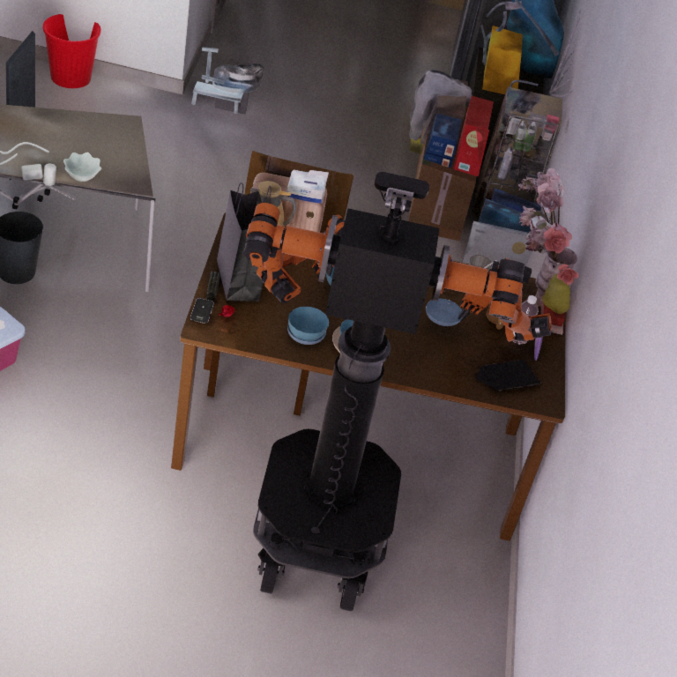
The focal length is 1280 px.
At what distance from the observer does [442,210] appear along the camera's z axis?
6.16m

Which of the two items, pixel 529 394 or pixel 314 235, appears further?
pixel 529 394

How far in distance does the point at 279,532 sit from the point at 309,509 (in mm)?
148

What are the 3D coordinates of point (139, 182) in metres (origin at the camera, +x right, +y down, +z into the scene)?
(-0.832, -0.651, 5.345)

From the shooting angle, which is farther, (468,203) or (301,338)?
(468,203)

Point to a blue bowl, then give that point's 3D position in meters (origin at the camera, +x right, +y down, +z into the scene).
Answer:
[305, 327], at (-0.116, -0.039, 4.485)

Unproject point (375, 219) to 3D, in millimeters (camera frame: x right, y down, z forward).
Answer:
(107, -346, 3730)

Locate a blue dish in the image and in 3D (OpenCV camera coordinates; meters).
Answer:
(442, 316), at (0.372, -0.081, 4.592)

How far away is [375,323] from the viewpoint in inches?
149.26

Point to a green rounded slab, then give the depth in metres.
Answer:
(552, 301), 4.653 metres

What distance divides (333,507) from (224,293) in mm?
865

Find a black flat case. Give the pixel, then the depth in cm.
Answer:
(504, 374), 446.3 cm

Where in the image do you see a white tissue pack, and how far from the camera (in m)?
(315,193), 4.648 m

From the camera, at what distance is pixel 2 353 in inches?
198.95

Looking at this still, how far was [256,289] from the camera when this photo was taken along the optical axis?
178.21 inches

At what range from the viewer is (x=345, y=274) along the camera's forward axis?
368.7cm

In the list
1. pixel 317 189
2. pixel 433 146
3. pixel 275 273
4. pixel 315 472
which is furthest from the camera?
pixel 433 146

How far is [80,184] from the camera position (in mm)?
5269

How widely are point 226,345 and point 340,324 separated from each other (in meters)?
0.43

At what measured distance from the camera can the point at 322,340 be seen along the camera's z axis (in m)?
4.46

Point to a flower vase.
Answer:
(549,185)

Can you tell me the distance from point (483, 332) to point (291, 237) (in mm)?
1171

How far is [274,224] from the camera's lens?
3742 millimetres
